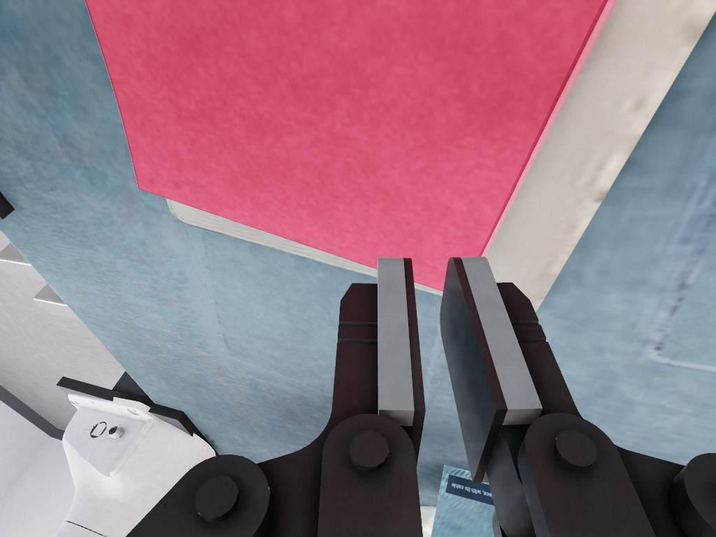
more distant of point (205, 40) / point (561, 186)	point (561, 186)
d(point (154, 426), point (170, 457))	44mm
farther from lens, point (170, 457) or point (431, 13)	point (170, 457)
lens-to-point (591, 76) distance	158mm
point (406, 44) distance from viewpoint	145mm
